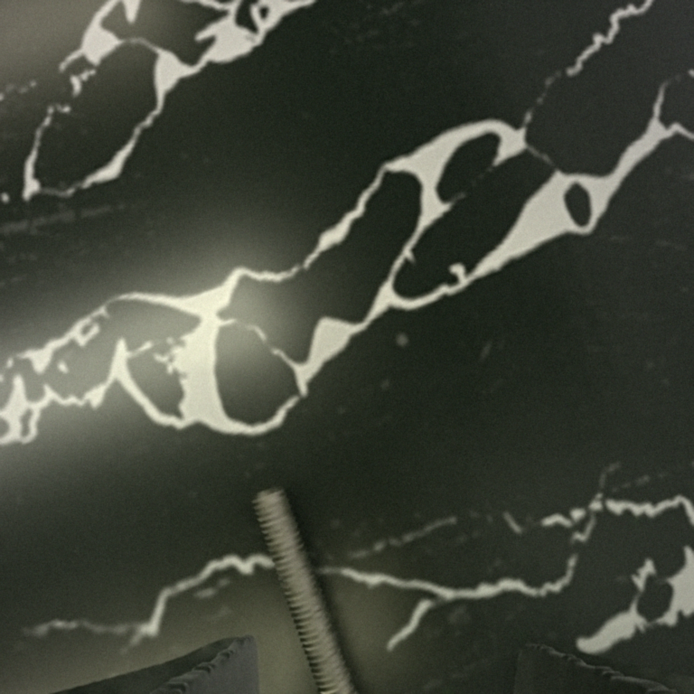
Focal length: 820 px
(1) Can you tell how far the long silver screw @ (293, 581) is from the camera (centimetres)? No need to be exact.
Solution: ~13 cm
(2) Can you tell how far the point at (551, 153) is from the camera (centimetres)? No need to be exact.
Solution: ~14 cm
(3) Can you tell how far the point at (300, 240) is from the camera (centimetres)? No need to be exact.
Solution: ~14 cm
